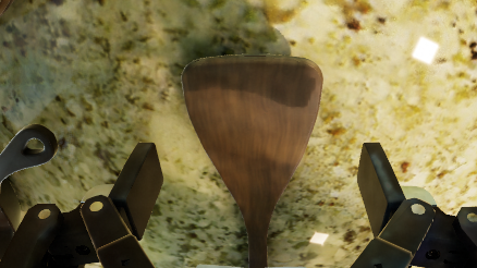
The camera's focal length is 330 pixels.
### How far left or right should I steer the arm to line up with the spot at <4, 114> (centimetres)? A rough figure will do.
left: 20 cm

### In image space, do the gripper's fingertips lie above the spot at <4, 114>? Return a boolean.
false

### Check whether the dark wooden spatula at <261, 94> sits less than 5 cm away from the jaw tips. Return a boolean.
true

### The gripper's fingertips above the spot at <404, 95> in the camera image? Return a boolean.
false

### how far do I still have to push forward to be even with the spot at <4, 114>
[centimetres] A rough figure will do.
5 cm

